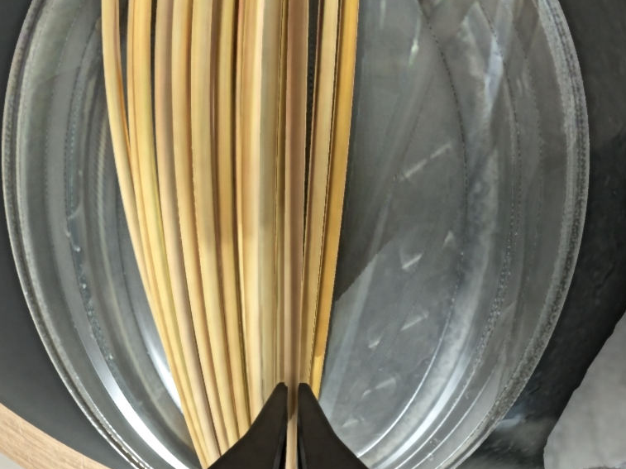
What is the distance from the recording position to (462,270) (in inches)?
4.39

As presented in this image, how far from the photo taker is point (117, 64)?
0.231ft

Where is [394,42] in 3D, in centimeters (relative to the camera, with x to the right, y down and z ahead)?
(2.5, -5.8, 8.8)

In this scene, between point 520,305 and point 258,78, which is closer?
point 258,78

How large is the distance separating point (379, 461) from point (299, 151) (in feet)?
0.517

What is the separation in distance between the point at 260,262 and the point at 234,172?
0.024 m

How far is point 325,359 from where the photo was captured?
12.5 centimetres

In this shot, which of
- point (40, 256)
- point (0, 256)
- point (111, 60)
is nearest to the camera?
point (111, 60)

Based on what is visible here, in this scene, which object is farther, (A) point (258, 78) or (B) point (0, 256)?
(B) point (0, 256)

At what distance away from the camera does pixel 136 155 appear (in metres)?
0.077

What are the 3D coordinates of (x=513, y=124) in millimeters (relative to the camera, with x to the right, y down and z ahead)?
(60, -34, 86)

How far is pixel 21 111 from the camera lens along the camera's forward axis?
0.071 m

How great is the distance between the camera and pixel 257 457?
5.5cm

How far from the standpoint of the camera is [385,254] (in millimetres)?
111

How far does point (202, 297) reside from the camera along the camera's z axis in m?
0.087

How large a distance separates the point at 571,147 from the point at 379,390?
0.119 meters

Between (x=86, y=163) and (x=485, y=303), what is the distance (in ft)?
0.475

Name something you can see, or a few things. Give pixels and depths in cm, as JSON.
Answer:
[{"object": "bamboo skewer", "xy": [295, 11], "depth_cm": 6.2}]
